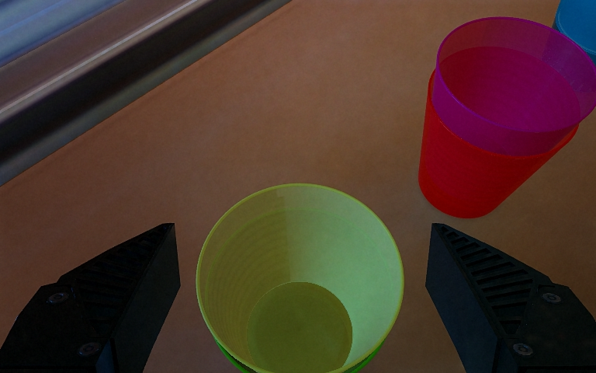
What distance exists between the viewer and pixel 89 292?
0.14 meters

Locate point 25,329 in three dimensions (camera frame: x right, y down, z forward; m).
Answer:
(-0.070, 0.037, 0.127)

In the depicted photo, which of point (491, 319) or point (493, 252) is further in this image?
point (493, 252)

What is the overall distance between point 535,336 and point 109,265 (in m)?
0.12

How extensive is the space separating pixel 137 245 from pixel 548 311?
5.04 inches

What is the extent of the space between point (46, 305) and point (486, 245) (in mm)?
137

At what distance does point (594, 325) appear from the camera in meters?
0.13

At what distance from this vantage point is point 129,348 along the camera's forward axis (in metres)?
0.14

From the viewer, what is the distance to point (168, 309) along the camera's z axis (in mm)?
175

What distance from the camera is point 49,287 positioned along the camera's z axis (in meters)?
0.14

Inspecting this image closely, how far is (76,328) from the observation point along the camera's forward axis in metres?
0.13

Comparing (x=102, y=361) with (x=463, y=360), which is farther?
(x=463, y=360)

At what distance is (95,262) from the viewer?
6.19 inches

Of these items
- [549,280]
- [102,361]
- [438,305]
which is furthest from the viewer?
[438,305]

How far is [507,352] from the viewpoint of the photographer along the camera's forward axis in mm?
120

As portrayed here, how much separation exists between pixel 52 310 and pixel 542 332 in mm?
129

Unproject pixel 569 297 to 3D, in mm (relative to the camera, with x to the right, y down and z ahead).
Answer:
(77, 31, 140)
